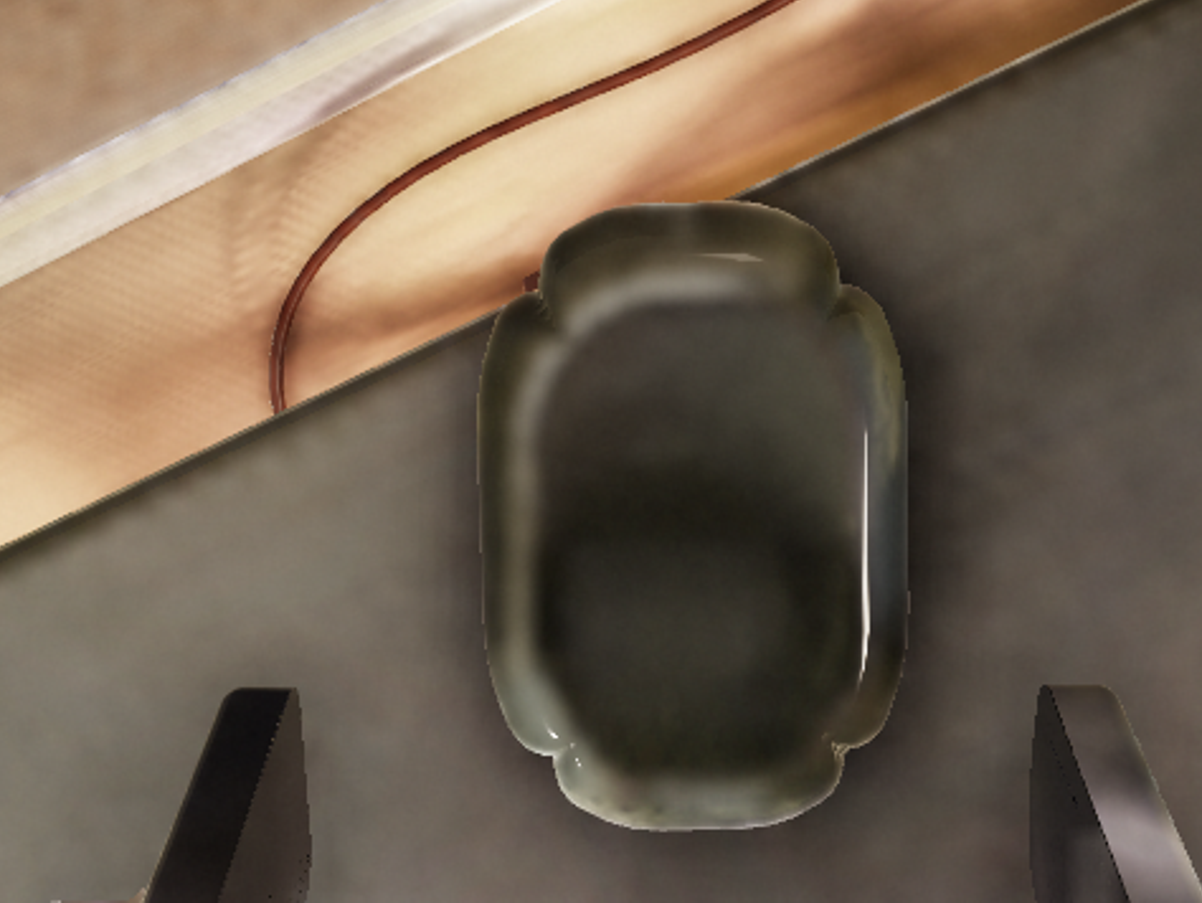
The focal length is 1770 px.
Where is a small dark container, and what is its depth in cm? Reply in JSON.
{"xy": [703, 594], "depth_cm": 18.5}
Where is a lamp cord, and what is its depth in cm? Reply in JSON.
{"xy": [470, 140], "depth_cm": 84.9}
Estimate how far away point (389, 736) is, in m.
0.209
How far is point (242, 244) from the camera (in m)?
0.862
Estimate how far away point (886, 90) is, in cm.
85.4
